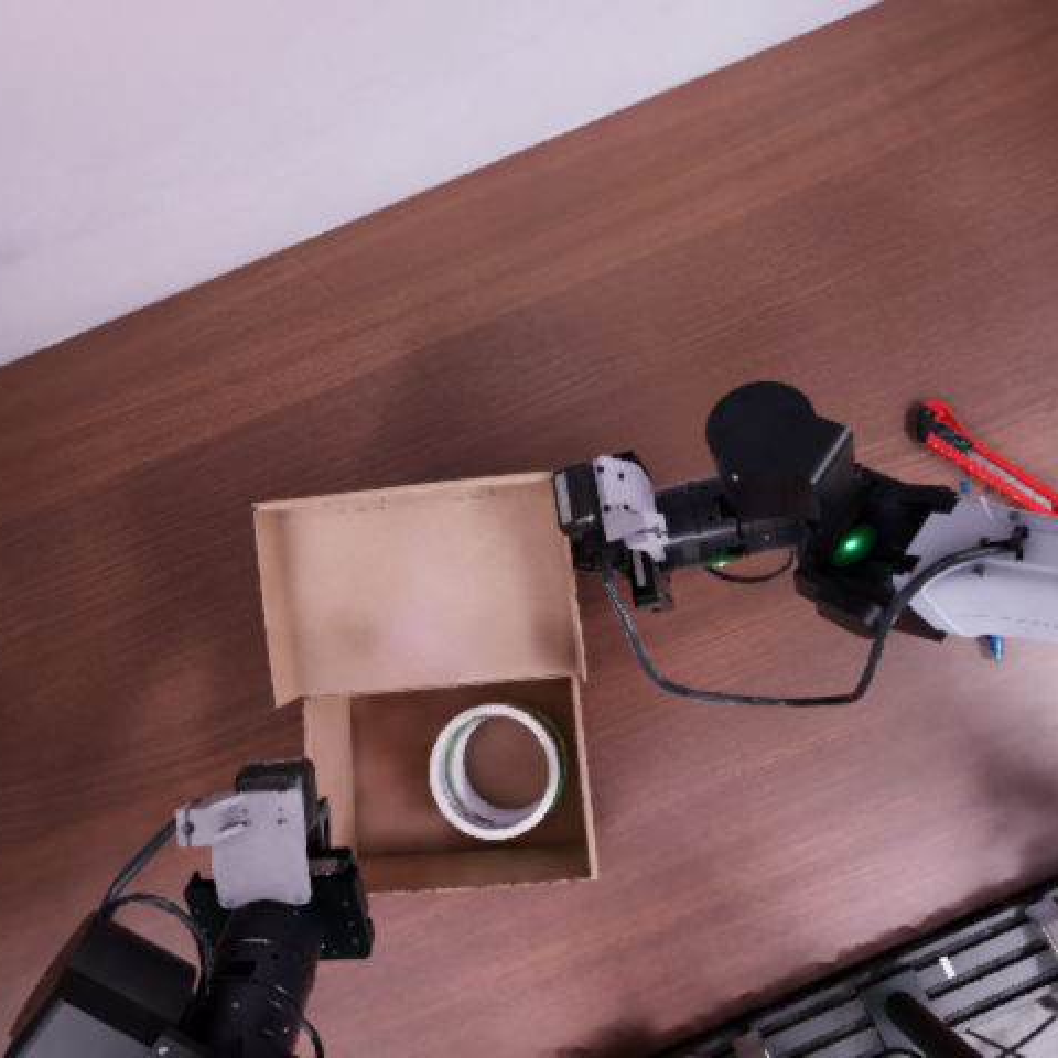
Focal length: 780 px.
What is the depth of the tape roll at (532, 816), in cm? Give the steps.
Physical span ≈ 9.1 cm
Opposite edges: (494, 703), (494, 839)
Span in the image = 839 − 703 = 136 px
Distance = focal length × physical span / span in the image = 780 × 9.1 / 136 = 52.2 cm
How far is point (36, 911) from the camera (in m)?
0.628
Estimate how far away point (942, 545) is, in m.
0.397
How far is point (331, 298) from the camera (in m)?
0.722
